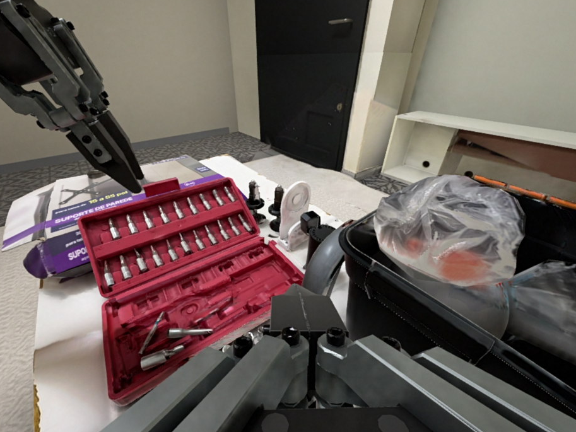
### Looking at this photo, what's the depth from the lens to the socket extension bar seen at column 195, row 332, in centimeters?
I'd estimate 25.4 centimeters.

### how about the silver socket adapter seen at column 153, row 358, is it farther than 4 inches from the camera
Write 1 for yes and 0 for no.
1

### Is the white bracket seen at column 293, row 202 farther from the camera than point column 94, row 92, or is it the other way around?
The more distant is the white bracket seen at column 293, row 202.

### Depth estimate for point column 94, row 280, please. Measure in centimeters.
32.9 centimeters from the camera.

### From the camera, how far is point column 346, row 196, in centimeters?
Close to 163.1 centimeters.

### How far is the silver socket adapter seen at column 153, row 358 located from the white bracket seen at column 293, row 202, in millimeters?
approx 275 millimeters

